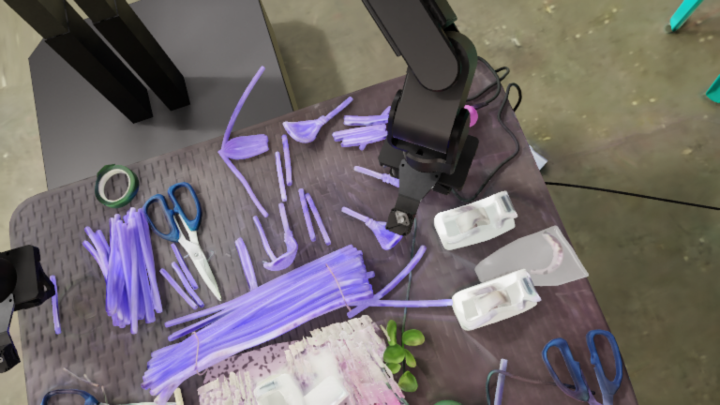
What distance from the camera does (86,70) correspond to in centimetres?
118.3

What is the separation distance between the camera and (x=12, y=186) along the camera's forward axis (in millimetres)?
1674

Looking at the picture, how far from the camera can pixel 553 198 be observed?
1.503m

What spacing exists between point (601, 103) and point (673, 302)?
1.769 feet

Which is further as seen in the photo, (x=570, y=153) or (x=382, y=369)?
(x=570, y=153)

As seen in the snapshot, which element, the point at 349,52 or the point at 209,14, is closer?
the point at 209,14

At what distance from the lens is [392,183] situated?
787 millimetres

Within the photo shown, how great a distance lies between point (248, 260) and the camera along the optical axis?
30.91 inches

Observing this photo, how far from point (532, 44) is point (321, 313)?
120.6 centimetres

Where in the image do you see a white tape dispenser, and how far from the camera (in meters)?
[502, 218], 0.740 meters

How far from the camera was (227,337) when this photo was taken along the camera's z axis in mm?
720

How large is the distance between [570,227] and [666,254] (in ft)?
0.757

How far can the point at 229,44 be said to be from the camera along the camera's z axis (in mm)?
1446

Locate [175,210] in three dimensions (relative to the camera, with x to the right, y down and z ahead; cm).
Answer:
(-25.4, 1.1, 81.2)

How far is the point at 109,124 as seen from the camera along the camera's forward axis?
55.57 inches

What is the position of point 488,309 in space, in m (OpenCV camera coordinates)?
(0.152, 0.127, 0.694)

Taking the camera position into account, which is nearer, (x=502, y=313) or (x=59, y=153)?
(x=502, y=313)

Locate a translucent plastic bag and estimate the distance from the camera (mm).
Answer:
(544,256), 739 mm

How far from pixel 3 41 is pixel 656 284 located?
1.999 metres
